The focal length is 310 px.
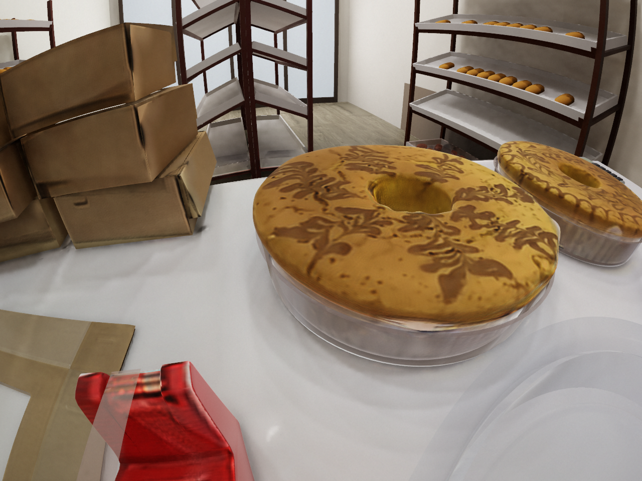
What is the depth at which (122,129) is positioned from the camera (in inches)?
8.90

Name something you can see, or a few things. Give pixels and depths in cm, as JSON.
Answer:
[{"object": "ring cake", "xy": [439, 258], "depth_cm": 18.0}, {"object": "box", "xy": [108, 56], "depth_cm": 19.2}]

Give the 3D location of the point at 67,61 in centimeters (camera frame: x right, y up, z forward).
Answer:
(-23.3, 16.5, 18.0)

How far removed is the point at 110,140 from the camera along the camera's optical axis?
0.752 feet

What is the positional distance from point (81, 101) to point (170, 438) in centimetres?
28.9

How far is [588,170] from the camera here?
346 mm

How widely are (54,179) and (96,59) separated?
13.8 cm

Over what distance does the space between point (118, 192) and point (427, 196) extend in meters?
0.316

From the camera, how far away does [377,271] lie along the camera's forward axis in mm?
171

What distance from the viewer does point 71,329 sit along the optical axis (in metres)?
0.199

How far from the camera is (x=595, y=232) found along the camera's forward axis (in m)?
0.250

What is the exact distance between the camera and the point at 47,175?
0.236 meters

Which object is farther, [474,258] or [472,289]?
[474,258]

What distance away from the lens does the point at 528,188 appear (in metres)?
0.304

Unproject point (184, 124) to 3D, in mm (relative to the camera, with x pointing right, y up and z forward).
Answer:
(-169, 144, 337)

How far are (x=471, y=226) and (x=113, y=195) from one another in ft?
1.107

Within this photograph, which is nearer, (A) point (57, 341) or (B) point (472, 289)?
(B) point (472, 289)

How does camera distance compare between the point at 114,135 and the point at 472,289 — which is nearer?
the point at 472,289
